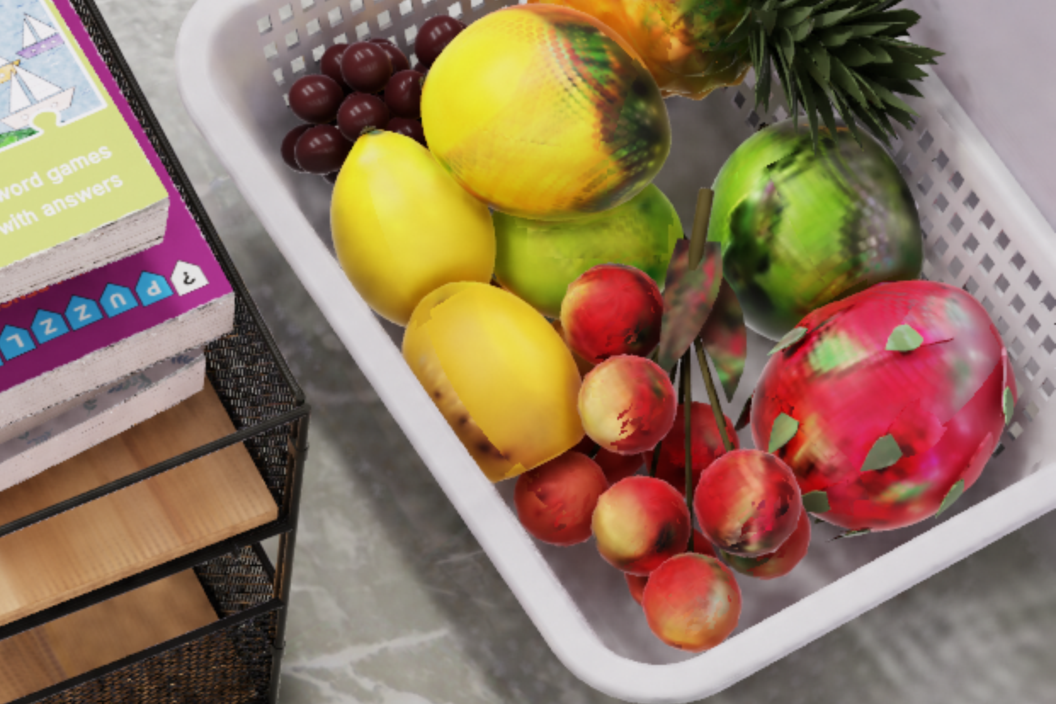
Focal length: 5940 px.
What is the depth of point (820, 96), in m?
2.29
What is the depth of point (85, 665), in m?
2.28
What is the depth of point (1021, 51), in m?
2.22
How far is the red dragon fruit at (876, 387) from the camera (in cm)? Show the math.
True span ≈ 9.1 cm
Edge pixels: (811, 311), (964, 491)
Span in the image = sqrt((964 - 811)^2 + (491 - 311)^2) = 236 px
Depth = focal length * true span / span in the image = 5940 * 9.1 / 236 = 229.0 cm
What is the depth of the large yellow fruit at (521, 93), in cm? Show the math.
True span ≈ 9.2 cm
Edge pixels: (460, 32), (629, 200)
Span in the image = sqrt((629 - 460)^2 + (200 - 32)^2) = 238 px
Depth = focal length * true span / span in the image = 5940 * 9.2 / 238 = 229.6 cm
